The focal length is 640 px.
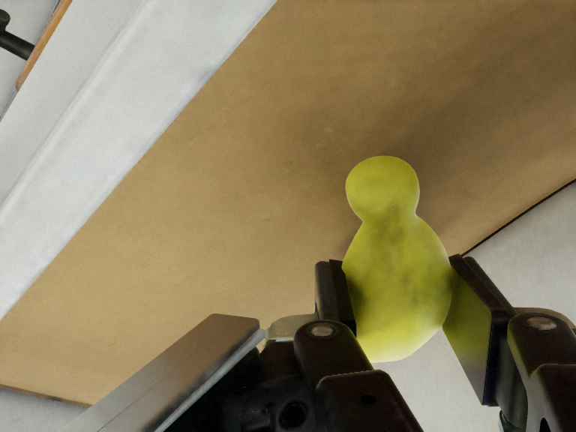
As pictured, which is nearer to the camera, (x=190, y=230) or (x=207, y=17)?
(x=207, y=17)

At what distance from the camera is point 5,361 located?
28.5cm

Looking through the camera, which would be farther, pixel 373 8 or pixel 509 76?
pixel 509 76

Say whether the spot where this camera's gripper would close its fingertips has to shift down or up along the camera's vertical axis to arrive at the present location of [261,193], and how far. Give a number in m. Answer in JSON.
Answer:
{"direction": "up", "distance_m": 0.026}

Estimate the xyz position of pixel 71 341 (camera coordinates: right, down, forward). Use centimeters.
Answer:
(-9.3, 5.4, 27.7)

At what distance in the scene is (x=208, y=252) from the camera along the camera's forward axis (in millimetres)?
229

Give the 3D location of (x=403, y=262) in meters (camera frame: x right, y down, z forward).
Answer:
(0.026, 0.011, 0.146)

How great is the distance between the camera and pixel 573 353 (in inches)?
4.46

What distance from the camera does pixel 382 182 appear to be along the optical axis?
0.457 feet

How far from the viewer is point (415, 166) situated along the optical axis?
20.5cm

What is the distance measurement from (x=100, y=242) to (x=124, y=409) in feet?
0.437

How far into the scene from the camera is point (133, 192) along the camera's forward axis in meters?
0.200

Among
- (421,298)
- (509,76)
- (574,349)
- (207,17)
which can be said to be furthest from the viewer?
(509,76)

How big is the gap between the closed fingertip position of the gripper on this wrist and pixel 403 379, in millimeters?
89

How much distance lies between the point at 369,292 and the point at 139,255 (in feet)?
0.344

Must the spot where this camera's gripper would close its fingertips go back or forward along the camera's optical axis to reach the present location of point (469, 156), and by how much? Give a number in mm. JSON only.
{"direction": "forward", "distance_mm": 34}

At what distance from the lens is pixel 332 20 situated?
158mm

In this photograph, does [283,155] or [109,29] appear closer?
[109,29]

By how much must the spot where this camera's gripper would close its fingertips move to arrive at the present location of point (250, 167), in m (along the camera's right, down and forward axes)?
(-0.039, -0.034, 0.025)

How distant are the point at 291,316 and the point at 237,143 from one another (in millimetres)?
65

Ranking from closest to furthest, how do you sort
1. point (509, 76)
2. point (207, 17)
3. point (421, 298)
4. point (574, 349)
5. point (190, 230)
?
point (207, 17) < point (574, 349) < point (421, 298) < point (509, 76) < point (190, 230)

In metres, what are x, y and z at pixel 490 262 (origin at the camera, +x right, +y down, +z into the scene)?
(0.075, 0.017, 0.237)

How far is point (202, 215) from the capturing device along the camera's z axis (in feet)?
0.696

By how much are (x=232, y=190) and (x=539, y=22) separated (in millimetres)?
100

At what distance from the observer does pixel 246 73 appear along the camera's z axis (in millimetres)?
169

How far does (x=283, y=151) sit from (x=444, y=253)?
0.201 ft
